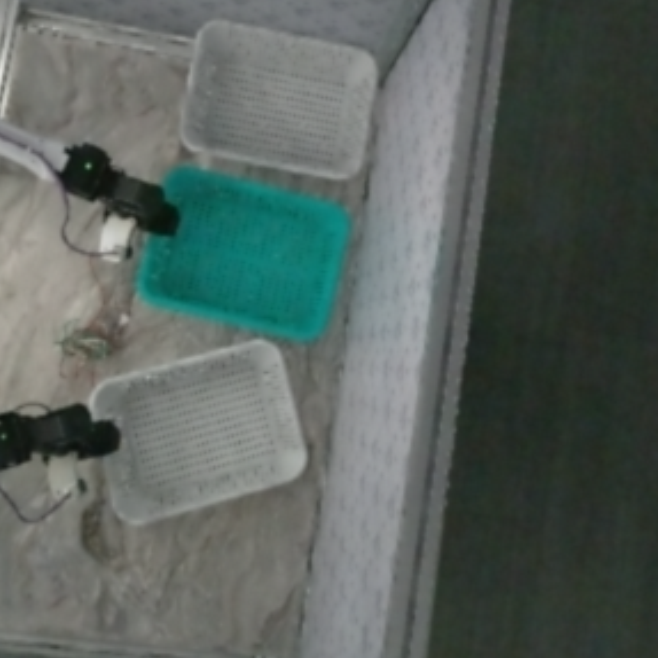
### How far does the spot at (x=253, y=489) lie from the point of view of this shot?
a. 10.8 feet b. 6.0 feet
b

### What's the depth of the teal basket near (x=239, y=312) in this frame?
a. 12.1 feet b. 6.2 feet c. 3.2 feet
b

### The spot at (x=363, y=76) is less than 4 feet from camera, true?
a. No b. Yes
a

### Which of these two is further from the camera: the spot at (x=452, y=558), the white basket near (x=106, y=395)?
a. the spot at (x=452, y=558) b. the white basket near (x=106, y=395)
a

### What's the z-distance of the spot at (x=361, y=10) from the camera?
a. 5.6 feet b. 8.8 feet
a

### Depth reading at the spot at (x=173, y=620)?
a. 15.7 feet b. 6.3 feet c. 4.0 feet d. 9.9 feet
b

